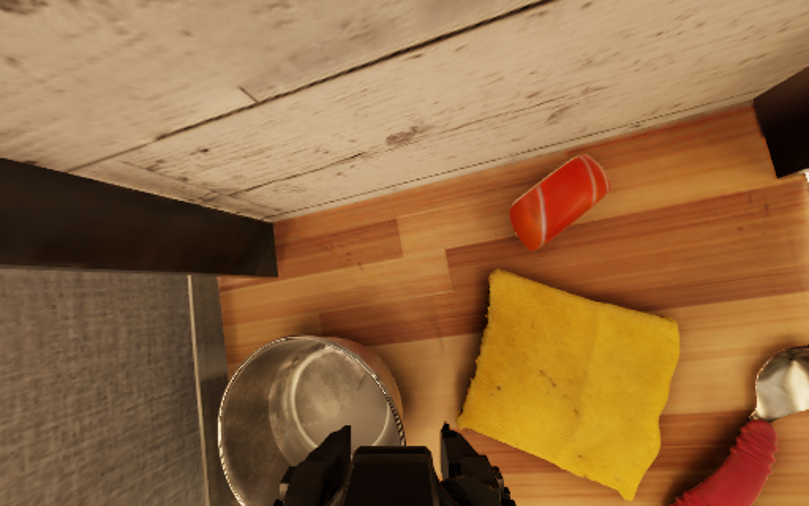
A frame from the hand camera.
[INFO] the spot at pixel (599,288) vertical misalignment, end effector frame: Up 9cm.
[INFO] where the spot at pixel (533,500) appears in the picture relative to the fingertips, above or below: Below.
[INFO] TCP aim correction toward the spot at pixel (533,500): Right 9cm / down 5cm.
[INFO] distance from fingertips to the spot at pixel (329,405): 7cm.
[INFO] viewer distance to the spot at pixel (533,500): 17cm.
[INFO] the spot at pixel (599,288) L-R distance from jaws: Right 13cm.
